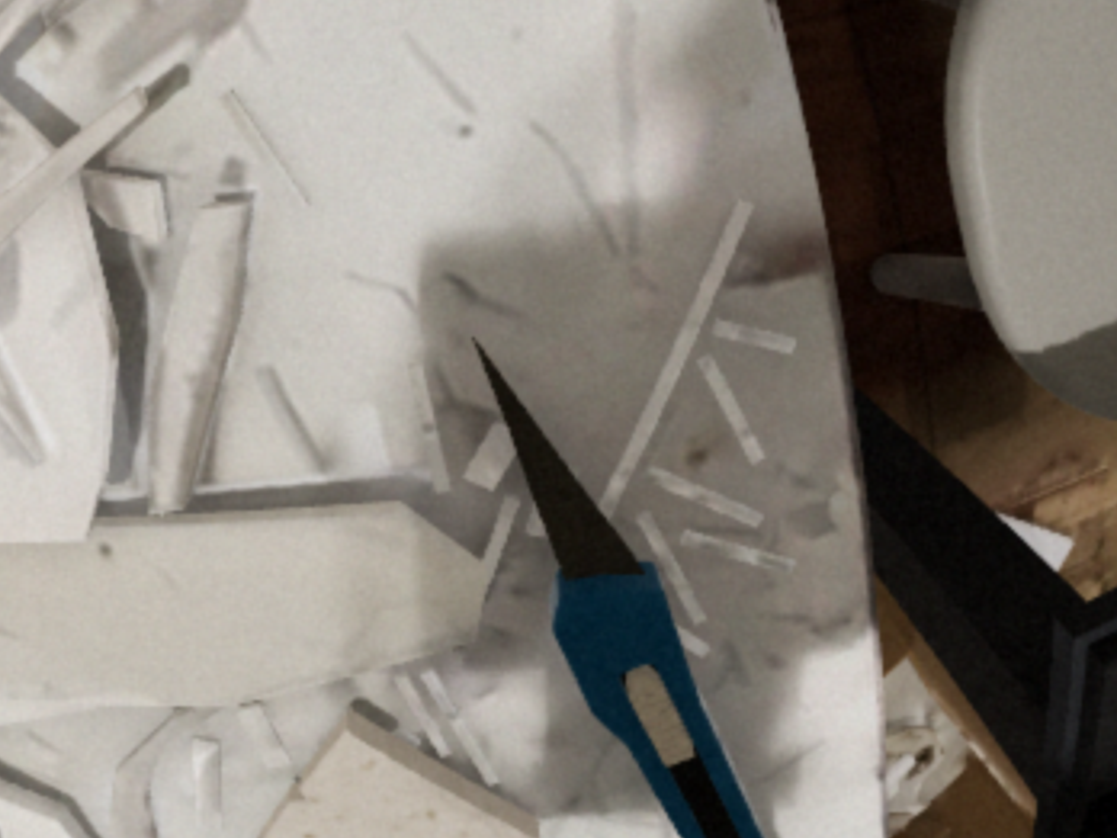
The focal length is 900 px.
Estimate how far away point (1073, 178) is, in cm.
31.1
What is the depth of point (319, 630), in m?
0.190
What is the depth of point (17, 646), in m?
0.197
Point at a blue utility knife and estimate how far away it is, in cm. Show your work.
Position in the image: (621, 634)
Edges: (561, 654), (670, 609)
Size in the image = sqrt((670 - 561)**2 + (654 - 609)**2) = 118 px
Real size ~ 2.6 cm
Depth = focal length * real size / size in the image = 900 * 2.6 / 118 = 19.8 cm
